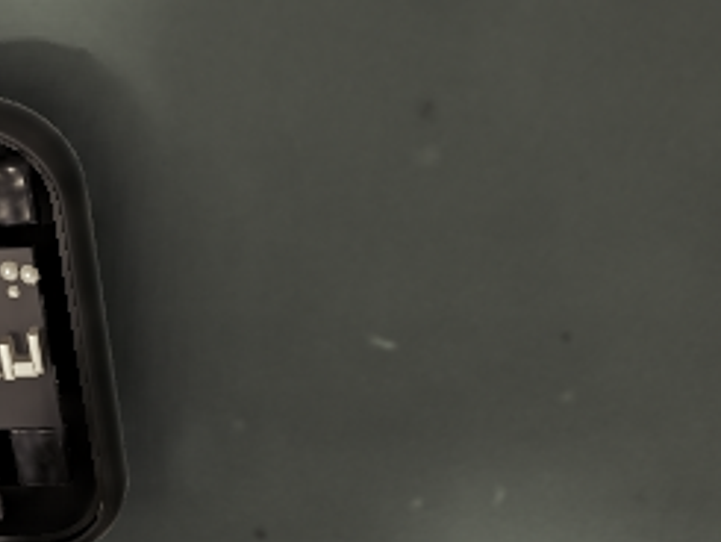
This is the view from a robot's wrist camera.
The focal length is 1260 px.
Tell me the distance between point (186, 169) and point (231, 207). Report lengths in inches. 0.2
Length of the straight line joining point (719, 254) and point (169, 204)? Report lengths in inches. 2.0
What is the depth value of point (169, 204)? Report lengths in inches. 4.4
